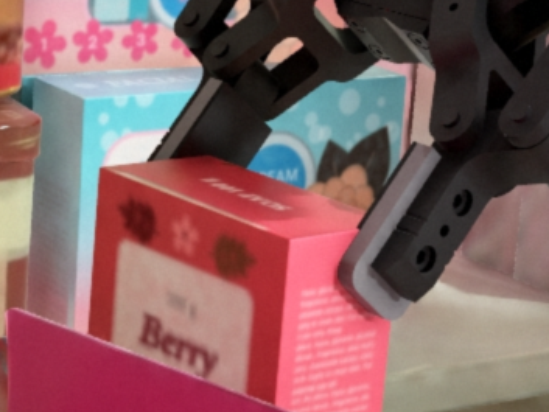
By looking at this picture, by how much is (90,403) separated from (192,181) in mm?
146

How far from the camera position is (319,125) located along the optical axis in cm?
82.3

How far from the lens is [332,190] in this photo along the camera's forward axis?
32.83 inches

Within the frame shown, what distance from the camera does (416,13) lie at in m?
0.551

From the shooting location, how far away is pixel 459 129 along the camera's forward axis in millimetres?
518

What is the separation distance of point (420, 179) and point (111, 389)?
0.451 ft

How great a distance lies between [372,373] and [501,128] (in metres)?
0.068

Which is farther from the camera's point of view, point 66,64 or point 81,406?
point 66,64

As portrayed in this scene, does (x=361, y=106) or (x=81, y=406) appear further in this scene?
(x=361, y=106)

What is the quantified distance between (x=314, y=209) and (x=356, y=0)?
0.062m

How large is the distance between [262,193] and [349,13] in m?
0.055

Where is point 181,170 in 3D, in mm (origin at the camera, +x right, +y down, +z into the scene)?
(-23, -9, 560)

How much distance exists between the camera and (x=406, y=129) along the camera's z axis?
101.2cm

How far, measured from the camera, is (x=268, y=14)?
0.580 metres

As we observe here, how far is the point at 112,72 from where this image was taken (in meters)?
0.811

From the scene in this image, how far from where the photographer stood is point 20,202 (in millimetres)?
759

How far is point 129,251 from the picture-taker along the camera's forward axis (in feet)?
1.805

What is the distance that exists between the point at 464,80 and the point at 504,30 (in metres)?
0.027

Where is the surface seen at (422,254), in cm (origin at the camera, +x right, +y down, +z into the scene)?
(3.4, 1.1, 52.2)

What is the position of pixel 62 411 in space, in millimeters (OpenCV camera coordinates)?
(-39, 38, 417)
